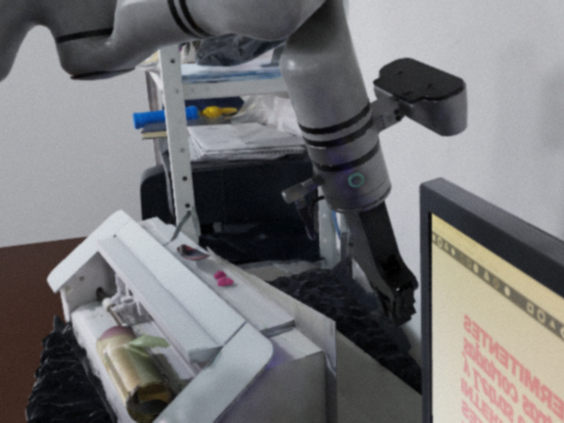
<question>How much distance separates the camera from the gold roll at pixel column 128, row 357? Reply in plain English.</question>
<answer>Depth: 73.1 cm.</answer>
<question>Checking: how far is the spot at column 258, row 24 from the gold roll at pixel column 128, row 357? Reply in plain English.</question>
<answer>~46.7 cm</answer>
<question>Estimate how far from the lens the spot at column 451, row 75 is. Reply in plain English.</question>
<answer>Looks like 49.3 cm.</answer>
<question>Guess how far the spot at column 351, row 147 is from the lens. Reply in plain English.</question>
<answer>It's 47.1 cm away.</answer>
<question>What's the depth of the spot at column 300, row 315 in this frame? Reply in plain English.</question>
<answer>Roughly 67.5 cm from the viewpoint.</answer>
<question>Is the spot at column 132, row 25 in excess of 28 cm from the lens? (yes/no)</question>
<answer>Yes</answer>
